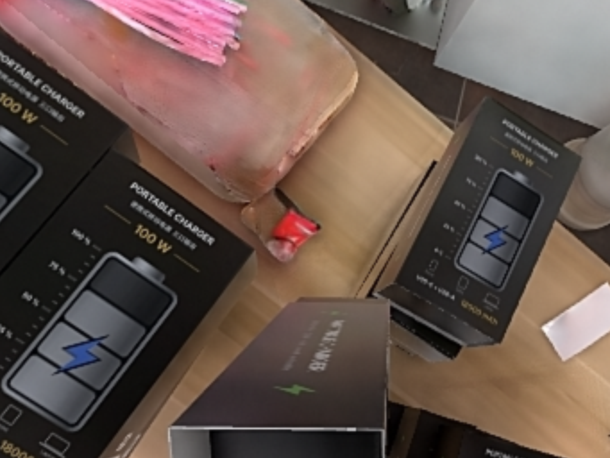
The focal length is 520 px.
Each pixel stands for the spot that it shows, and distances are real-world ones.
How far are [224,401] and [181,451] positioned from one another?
2.0cm

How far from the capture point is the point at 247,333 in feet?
1.80

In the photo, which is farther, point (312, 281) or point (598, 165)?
point (598, 165)

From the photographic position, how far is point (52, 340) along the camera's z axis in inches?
11.58

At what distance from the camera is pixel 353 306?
304 millimetres

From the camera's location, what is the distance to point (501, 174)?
0.43 m

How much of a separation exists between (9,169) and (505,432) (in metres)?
0.53

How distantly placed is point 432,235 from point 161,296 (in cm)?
21.0

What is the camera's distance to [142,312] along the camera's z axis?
1.000 feet

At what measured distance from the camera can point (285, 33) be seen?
2.005 ft

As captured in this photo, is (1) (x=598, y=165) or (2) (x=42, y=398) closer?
(2) (x=42, y=398)

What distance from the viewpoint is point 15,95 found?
1.082ft

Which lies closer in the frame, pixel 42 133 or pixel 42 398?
pixel 42 398

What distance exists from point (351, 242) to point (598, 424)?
0.38 metres

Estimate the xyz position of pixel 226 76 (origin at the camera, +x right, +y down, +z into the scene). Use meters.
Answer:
(-0.075, -0.146, 0.579)

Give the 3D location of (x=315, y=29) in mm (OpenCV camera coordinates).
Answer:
(17, -205, 616)

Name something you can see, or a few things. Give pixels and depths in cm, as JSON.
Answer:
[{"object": "large black printed box", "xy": [20, 407], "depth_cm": 28.2}]

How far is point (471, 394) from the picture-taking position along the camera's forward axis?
565 millimetres
